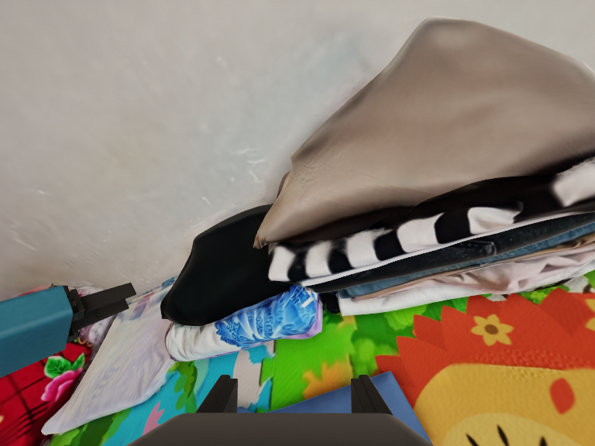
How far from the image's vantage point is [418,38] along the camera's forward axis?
0.917ft

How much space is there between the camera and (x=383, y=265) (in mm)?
242

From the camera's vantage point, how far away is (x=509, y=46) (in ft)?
0.677

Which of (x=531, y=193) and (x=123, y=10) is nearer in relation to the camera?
(x=531, y=193)

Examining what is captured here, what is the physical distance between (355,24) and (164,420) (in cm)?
73.7

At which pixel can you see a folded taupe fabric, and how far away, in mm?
(423, 122), 221 mm

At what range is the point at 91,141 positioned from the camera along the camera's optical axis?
456 mm

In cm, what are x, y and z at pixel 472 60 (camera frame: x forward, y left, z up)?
(22.1, -17.7, 16.4)

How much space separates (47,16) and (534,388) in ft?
2.520

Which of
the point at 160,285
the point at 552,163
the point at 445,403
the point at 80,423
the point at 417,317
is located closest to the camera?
the point at 552,163

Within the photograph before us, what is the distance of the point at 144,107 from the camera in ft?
1.395

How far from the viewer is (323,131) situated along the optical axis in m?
0.364

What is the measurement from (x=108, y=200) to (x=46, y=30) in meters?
0.320

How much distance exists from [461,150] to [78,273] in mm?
979

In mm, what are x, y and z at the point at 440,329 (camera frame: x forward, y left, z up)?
(250, -163, -121)

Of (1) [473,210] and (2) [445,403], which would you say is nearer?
(1) [473,210]

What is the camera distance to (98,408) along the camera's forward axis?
0.437 metres

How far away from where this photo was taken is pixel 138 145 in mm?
466

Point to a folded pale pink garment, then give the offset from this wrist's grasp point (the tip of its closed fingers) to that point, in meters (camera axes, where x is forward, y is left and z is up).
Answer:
[534, 278], offset (0.128, -0.232, 0.017)
